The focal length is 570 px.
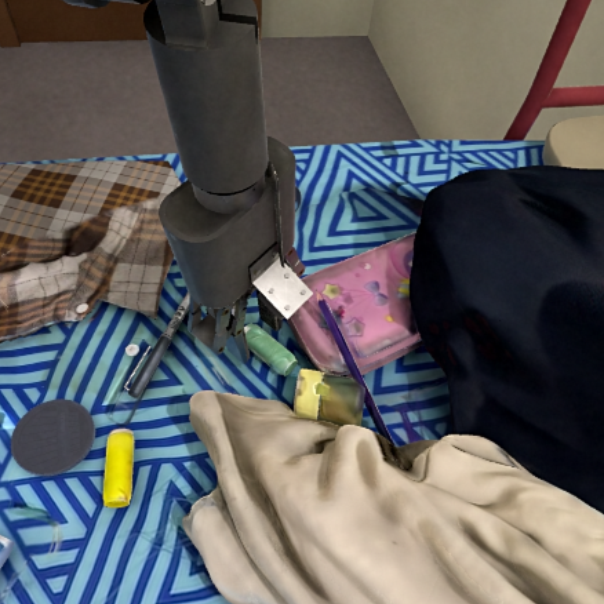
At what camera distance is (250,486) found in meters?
0.41

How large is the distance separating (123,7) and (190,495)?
2.05 m

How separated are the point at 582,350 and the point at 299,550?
0.830 feet

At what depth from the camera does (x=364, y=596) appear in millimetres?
362

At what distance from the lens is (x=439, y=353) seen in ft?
1.60

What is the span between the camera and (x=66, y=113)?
1.88 m

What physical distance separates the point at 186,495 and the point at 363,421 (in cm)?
16.0

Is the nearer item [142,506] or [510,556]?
[510,556]

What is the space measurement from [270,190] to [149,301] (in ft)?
0.84

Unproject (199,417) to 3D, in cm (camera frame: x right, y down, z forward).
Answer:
(-8.0, 9.0, 44.3)

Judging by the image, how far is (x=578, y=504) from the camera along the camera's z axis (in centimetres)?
37.5

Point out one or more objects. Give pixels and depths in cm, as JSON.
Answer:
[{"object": "purple pencil", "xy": [350, 366], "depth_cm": 47.5}, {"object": "green thread spool", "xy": [264, 349], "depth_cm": 50.7}, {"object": "yellow container", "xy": [308, 397], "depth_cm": 46.2}, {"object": "yellow thread spool", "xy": [117, 490], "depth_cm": 42.7}]

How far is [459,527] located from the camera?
37.1 cm

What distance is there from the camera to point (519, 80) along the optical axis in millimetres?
1360

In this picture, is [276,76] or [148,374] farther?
[276,76]

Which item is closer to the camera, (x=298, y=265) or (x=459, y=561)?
(x=459, y=561)

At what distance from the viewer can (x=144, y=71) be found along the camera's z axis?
2.04 metres

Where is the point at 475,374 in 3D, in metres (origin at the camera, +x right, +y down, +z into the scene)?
(0.139, 0.058, 0.450)
